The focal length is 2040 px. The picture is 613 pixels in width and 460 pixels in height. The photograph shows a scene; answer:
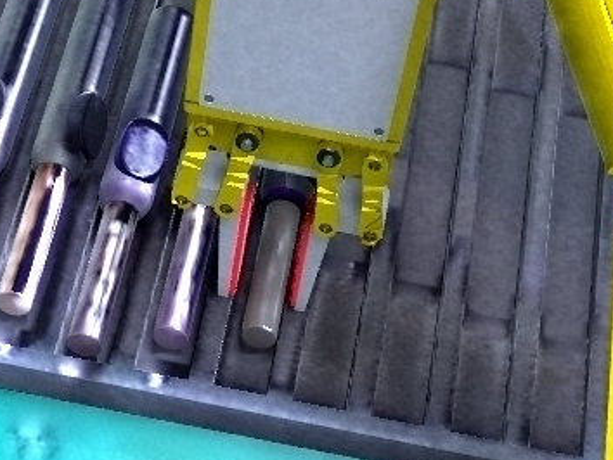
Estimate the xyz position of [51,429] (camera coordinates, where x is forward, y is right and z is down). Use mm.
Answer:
(908, -114, 89)

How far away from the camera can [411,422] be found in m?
0.923

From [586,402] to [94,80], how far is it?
0.287 meters

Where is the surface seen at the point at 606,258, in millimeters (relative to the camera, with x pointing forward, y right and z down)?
(994, 147, 14)

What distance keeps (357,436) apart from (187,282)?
10.6 cm

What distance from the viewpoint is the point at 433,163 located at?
3.390ft

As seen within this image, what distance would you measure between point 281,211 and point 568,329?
148 mm

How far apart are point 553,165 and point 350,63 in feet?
0.806

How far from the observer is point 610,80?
0.655 metres

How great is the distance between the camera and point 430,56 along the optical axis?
1.085m

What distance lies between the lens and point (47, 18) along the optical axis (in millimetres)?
1036

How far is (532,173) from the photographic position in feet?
3.365

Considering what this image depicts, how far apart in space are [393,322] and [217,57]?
195 mm

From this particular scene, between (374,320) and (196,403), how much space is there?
0.098 meters

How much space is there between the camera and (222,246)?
36.11 inches

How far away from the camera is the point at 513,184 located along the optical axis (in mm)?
1031

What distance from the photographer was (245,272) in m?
0.969

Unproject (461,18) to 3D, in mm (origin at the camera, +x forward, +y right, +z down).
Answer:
(1109, 84, -115)
